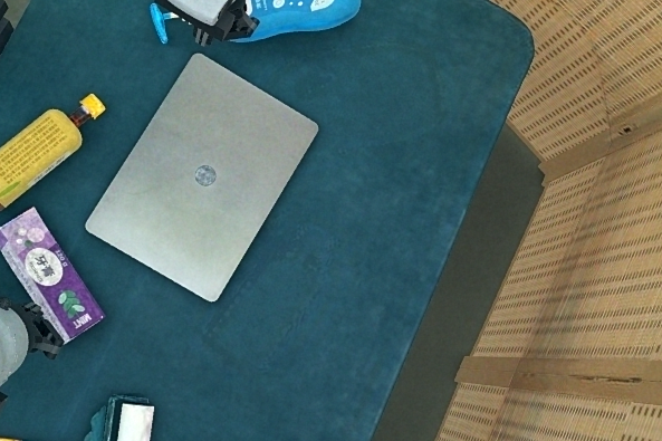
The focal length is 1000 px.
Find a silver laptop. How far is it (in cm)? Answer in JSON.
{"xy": [198, 240], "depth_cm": 141.2}
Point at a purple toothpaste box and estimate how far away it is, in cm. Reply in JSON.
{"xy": [29, 253], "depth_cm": 136.3}
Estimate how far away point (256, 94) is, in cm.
145.4
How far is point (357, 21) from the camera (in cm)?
151.0
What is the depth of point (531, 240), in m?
2.186
